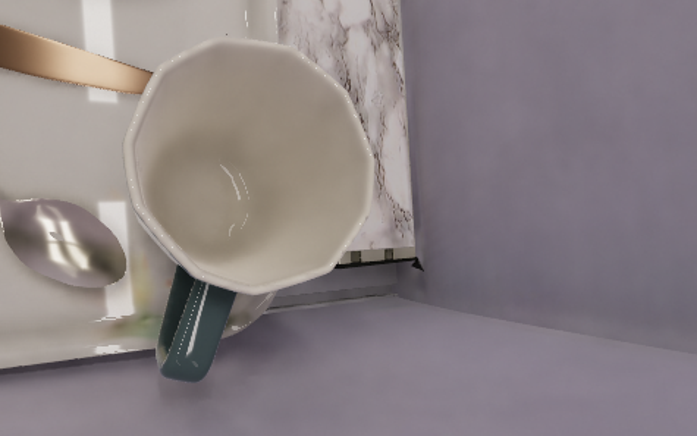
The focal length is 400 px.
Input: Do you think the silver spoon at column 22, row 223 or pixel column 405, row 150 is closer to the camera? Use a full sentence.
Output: The silver spoon at column 22, row 223 and pixel column 405, row 150 differ in depth, and the closer of them is the silver spoon at column 22, row 223.
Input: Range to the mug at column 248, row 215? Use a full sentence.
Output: The range from the camera to the mug at column 248, row 215 is 23.1 cm.
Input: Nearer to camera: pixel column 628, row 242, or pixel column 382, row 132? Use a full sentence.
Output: Measured from the camera, the closer of pixel column 628, row 242 and pixel column 382, row 132 is pixel column 628, row 242.
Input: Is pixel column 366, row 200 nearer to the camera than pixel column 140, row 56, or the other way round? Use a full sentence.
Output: The nearer to the camera, of pixel column 140, row 56 and pixel column 366, row 200, is pixel column 366, row 200.
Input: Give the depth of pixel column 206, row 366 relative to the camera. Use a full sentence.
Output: Pixel column 206, row 366 sits 12.8 cm from the camera.
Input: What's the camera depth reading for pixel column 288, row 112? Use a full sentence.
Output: Along the camera's viewing axis, pixel column 288, row 112 is 17.4 cm out.
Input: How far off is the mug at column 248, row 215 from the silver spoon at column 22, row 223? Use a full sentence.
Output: Between the silver spoon at column 22, row 223 and the mug at column 248, row 215, the distance is 11.0 cm.
